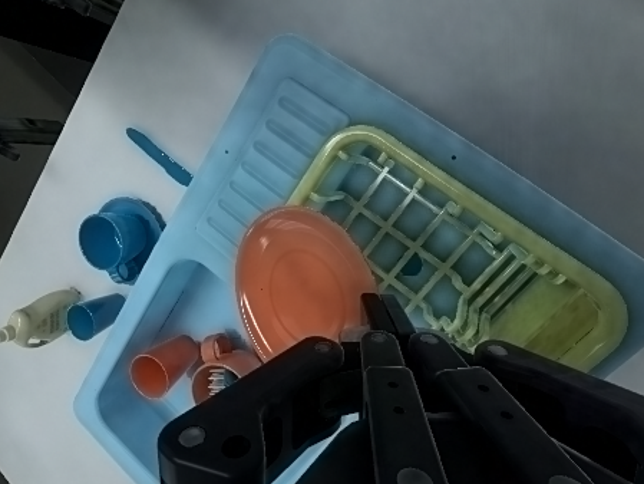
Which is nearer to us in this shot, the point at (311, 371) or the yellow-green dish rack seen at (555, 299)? the point at (311, 371)
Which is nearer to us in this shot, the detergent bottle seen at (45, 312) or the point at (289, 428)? the point at (289, 428)
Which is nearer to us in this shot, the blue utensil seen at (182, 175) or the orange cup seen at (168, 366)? the orange cup
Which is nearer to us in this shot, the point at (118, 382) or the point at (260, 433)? the point at (260, 433)
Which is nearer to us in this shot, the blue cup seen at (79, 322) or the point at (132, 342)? the point at (132, 342)
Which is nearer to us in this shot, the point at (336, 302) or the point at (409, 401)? the point at (409, 401)
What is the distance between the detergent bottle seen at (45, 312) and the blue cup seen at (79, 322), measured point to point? around 44 millimeters
